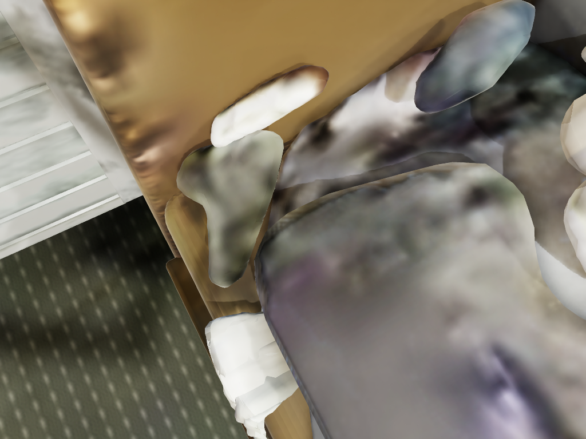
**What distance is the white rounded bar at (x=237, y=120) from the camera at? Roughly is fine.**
33 cm or so.

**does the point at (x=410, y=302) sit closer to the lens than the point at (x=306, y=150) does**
Yes

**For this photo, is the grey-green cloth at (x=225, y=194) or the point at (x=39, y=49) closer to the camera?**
Going with the grey-green cloth at (x=225, y=194).

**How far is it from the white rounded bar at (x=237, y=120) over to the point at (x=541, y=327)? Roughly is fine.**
~22 cm

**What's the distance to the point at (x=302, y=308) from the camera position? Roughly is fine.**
34 cm or so.

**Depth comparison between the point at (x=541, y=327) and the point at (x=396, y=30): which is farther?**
It's the point at (x=396, y=30).

